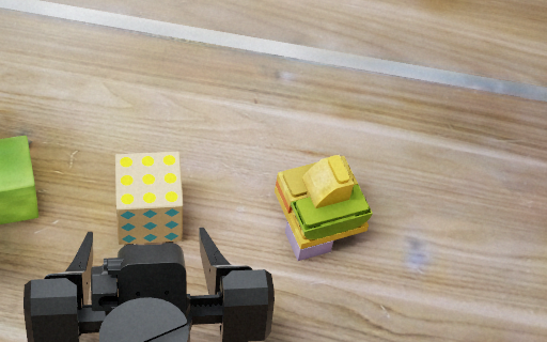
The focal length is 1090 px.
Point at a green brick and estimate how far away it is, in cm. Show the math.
Pixel: (334, 222)
Edges: (298, 222), (367, 203)
Apparent size = √((367 − 298)² + (222 − 203)²) = 72 px
Physical size ≈ 6.3 cm
Distance from the camera = focal length × physical size / apparent size = 1090 × 6.3 / 72 = 95.4 cm
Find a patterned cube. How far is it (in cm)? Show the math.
Pixel: (154, 211)
Edges: (147, 152), (151, 242)
Apparent size = √((151 − 147)² + (242 − 152)²) = 90 px
Physical size ≈ 7.9 cm
Distance from the camera = focal length × physical size / apparent size = 1090 × 7.9 / 90 = 95.7 cm
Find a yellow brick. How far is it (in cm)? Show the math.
Pixel: (326, 188)
Edges: (320, 159), (335, 203)
Apparent size = √((335 − 320)² + (203 − 159)²) = 46 px
Physical size ≈ 4.0 cm
Distance from the camera = focal length × physical size / apparent size = 1090 × 4.0 / 46 = 94.8 cm
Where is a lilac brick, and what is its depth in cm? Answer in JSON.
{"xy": [298, 254], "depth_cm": 95.2}
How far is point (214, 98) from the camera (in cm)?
105.6
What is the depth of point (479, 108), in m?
1.083
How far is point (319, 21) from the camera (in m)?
1.129
